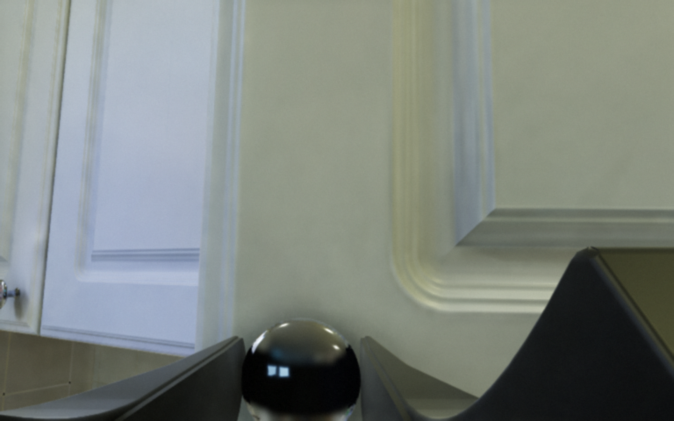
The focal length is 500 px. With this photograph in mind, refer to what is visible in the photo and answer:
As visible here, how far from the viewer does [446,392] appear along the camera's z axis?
72 millimetres

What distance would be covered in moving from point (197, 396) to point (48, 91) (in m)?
0.584

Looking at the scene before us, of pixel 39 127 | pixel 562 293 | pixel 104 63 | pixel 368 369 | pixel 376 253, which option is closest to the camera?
pixel 562 293

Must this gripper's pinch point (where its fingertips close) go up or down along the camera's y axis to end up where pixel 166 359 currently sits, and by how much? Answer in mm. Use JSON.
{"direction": "down", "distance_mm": 221}

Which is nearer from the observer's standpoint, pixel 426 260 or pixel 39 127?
pixel 426 260

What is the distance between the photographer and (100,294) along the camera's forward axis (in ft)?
1.524

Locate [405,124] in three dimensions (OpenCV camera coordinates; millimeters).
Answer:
(21, -27, 154)

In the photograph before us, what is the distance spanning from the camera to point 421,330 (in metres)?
0.143

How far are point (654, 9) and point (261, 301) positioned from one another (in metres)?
0.149

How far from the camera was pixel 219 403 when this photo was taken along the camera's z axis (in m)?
0.105

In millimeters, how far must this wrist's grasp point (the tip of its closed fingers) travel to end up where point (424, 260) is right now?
47

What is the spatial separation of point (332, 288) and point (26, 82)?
24.37 inches

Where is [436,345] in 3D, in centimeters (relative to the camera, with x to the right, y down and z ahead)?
(2.9, 3.9, 14.3)

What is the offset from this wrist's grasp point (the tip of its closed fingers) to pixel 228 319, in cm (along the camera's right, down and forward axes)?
(-2.2, -0.4, 1.6)

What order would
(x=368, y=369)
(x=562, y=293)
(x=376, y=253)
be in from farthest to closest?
(x=376, y=253) > (x=368, y=369) > (x=562, y=293)

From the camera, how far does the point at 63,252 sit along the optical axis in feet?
1.660

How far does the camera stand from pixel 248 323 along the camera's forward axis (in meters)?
0.146

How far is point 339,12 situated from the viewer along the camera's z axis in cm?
15.8

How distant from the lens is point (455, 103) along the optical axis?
0.517 feet

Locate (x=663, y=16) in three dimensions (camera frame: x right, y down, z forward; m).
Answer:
(0.100, -0.060, 0.152)

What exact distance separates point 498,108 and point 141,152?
15.10 inches

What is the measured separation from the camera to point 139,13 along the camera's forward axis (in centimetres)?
48.5

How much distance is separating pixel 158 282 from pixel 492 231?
345 millimetres

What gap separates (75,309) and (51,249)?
0.080 metres

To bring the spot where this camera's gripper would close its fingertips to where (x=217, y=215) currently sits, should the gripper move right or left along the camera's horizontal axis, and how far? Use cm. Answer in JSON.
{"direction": "left", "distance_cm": 2.7}

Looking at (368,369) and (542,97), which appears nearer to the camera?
(368,369)
